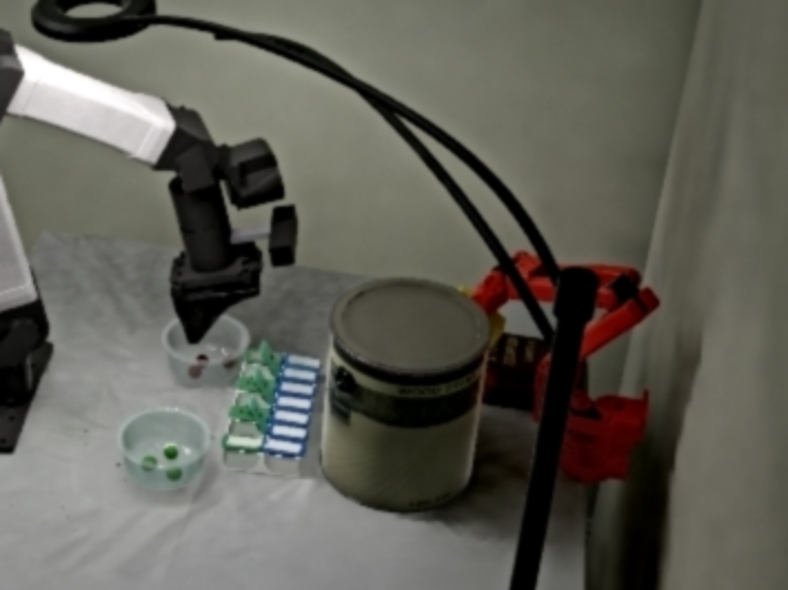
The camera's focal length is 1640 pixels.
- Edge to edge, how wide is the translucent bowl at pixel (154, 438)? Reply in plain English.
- 10 cm, roughly.
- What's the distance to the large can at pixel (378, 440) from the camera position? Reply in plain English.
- 172 cm or so.
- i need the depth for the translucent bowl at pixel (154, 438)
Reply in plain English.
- Depth: 184 cm.
